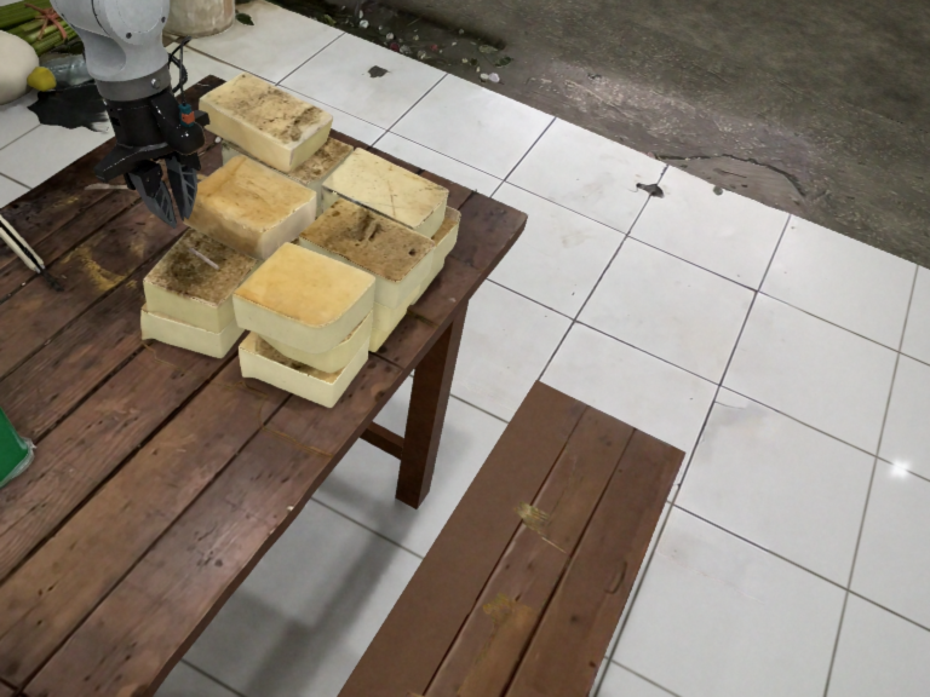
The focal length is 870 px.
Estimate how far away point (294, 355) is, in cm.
102.3
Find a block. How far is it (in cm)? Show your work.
Location: (213, 346)
Endpoints: (140, 323), (237, 339)
Apparent span = √((237 − 140)² + (339 − 323)²) = 98 px
Real span ≈ 11.6 cm
Distance = focal length × real span ÷ apparent span = 870 × 11.6 ÷ 98 = 103.0 cm
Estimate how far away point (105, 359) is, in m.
1.054
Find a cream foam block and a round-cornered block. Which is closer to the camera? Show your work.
Cream foam block: at (236, 107), depth ≈ 109.7 cm
Round-cornered block: at (325, 287), depth ≈ 98.1 cm
Depths: 98.1 < 109.7
Answer: round-cornered block
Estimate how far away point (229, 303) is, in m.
1.028
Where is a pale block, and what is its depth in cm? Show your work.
Location: (402, 195)
Endpoints: (327, 177), (445, 204)
Apparent span = √((445 − 327)² + (204 − 177)²) = 121 px
Real span ≈ 15.4 cm
Distance = focal length × real span ÷ apparent span = 870 × 15.4 ÷ 121 = 110.7 cm
